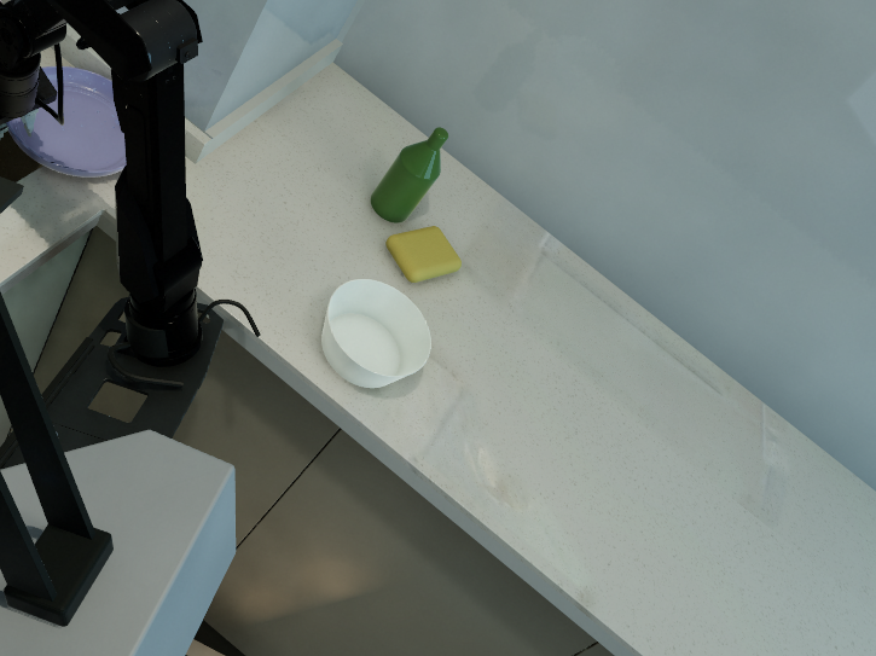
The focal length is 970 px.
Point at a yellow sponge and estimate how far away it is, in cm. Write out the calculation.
Pixel: (422, 263)
Edges: (417, 229), (430, 279)
Size in the image = √((430 - 417)² + (279 - 229)²) = 52 px
Physical size ≈ 8.4 cm
Distance from the camera = focal length · physical size / size in the image = 970 · 8.4 / 52 = 156.7 cm
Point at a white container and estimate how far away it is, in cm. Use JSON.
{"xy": [359, 348], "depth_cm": 134.2}
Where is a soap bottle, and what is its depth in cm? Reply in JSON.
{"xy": [406, 180], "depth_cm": 147.6}
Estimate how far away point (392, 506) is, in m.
1.378
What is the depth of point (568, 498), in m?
1.344
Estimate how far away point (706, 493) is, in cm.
147.3
